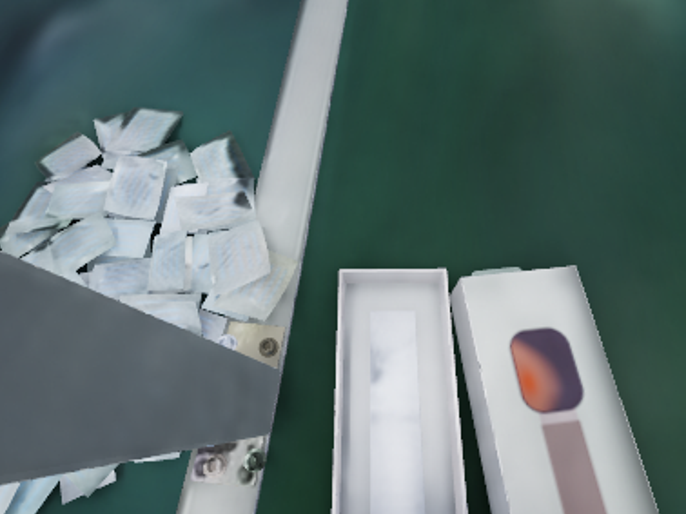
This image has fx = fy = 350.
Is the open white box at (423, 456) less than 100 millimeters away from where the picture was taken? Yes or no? No.
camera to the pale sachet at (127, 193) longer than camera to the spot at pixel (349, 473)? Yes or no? Yes.
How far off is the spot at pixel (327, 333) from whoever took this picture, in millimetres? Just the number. 239
